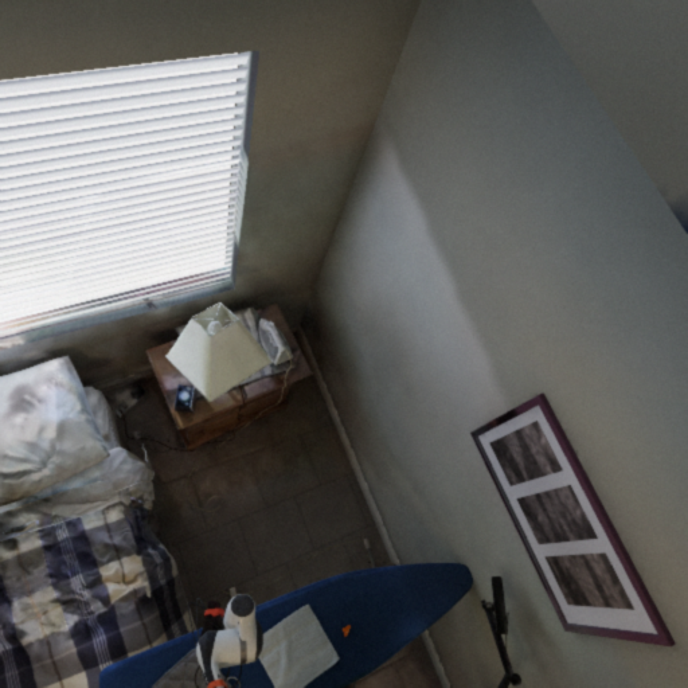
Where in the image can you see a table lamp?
[199,344]

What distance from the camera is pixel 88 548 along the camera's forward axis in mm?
2135

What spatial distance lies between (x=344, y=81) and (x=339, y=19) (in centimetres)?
21.9

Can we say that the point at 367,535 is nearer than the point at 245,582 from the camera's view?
No

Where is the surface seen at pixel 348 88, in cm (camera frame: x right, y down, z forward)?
(1.4, -75.9, 168.6)

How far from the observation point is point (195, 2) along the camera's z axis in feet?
4.083

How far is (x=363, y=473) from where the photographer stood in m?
3.101

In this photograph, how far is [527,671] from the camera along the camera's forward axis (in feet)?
6.688

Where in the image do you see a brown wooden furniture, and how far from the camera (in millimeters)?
(255, 406), 2918 millimeters

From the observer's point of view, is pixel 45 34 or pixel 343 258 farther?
pixel 343 258

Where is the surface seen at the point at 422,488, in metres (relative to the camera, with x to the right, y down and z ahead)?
(0.335, 0.615, 2.421)

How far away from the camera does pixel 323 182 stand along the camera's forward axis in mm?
2087

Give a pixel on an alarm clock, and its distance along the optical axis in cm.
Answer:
[182, 399], 240.3 cm

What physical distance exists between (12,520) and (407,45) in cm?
210.6

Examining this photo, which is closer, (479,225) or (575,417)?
(575,417)

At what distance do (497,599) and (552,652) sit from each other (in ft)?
0.769

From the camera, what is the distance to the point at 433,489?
2.324 meters

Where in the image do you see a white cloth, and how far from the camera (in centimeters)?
[301, 632], 201.3 centimeters

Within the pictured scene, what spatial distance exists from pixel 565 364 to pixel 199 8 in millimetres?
1181

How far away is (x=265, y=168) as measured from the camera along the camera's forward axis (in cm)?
187.9

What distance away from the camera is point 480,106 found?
55.27 inches
